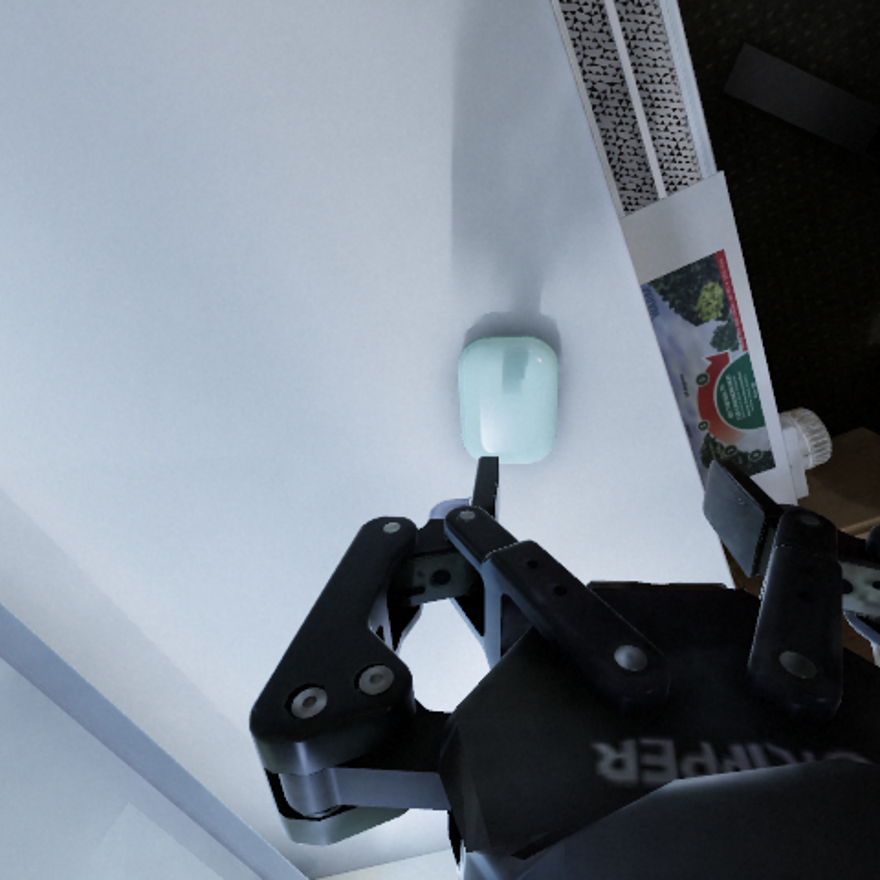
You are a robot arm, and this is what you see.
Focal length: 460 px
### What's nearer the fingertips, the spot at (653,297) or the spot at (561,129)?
The spot at (561,129).

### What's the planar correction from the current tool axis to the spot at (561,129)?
0.015 m to the left and 0.120 m up.

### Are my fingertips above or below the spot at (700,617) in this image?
Above.

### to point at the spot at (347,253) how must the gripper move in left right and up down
0.106 m to the left and 0.074 m up.

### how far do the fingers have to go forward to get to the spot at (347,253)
Roughly 0.059 m.

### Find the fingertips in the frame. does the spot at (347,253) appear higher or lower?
Higher.

